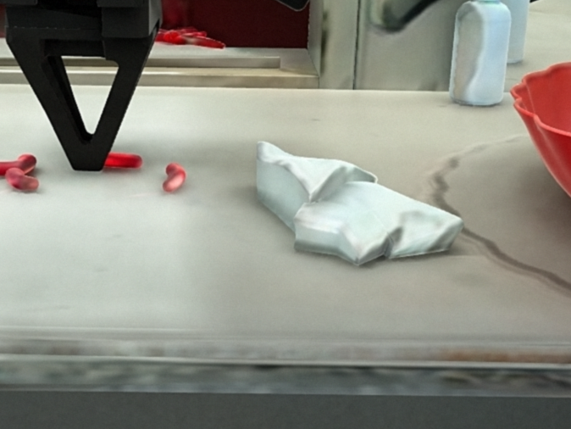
depth of the white crumpled tissue located at (324, 217)	421 mm.
d_depth(the spot at (279, 71), the spot at (405, 235))	272 mm.
range to the spot at (84, 131)	516 mm.
dist the spot at (72, 66) to the spot at (220, 31)	122 mm.
the spot at (330, 414) depth	331 mm.
camera range to the spot at (72, 66)	691 mm.
distance between the spot at (279, 71) and the white crumpled tissue located at (324, 217)	291 mm.
the spot at (220, 31) z distance from camera	760 mm.
